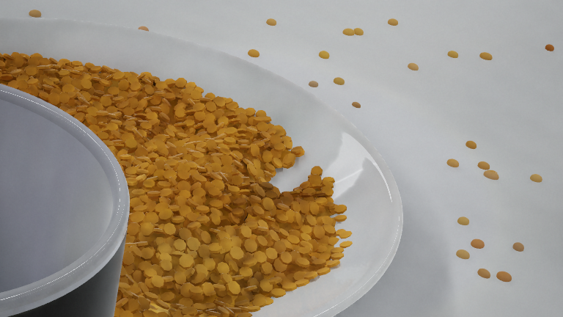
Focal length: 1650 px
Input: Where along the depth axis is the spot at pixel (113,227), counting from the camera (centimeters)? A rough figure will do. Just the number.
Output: 31
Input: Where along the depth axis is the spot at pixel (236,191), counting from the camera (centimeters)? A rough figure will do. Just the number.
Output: 49
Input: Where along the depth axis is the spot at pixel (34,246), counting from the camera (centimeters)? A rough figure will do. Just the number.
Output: 36
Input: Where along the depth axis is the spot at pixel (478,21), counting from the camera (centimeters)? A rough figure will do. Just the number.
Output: 67
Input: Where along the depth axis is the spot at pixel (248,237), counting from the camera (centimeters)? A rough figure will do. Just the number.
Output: 48
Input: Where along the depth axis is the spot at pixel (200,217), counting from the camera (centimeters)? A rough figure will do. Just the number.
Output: 47
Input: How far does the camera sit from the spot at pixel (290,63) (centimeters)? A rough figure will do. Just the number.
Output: 61
